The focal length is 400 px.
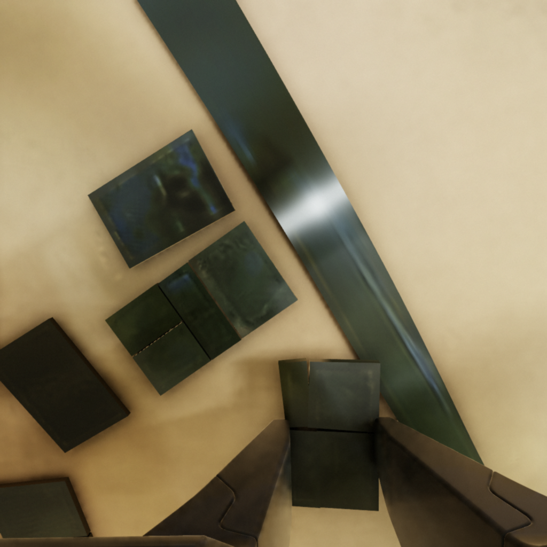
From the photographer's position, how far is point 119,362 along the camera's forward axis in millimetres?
126

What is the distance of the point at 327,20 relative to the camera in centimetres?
11.2

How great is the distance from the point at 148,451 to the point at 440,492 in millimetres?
98

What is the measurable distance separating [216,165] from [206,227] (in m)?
0.019

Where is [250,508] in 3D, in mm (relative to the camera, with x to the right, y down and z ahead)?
(-3, 34, 57)

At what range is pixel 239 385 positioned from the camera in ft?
0.415

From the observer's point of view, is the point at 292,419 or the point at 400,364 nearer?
the point at 292,419

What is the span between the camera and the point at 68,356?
0.405 feet

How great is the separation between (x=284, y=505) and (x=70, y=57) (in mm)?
129

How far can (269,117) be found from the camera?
113 mm

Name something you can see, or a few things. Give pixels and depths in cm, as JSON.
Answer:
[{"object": "long dark strip", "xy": [209, 39], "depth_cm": 11.1}, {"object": "dark square tile", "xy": [244, 305], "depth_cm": 12.0}, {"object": "black rectangular tile", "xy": [68, 399], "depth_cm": 12.5}]

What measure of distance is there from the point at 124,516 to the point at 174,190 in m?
0.109

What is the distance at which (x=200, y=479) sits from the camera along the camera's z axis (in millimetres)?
131

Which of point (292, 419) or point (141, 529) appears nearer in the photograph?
point (292, 419)

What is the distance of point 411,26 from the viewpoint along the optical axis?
0.112 m

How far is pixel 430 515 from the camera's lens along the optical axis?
0.223 ft

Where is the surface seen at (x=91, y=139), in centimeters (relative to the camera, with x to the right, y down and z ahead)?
(-5.4, -4.0, 11.8)
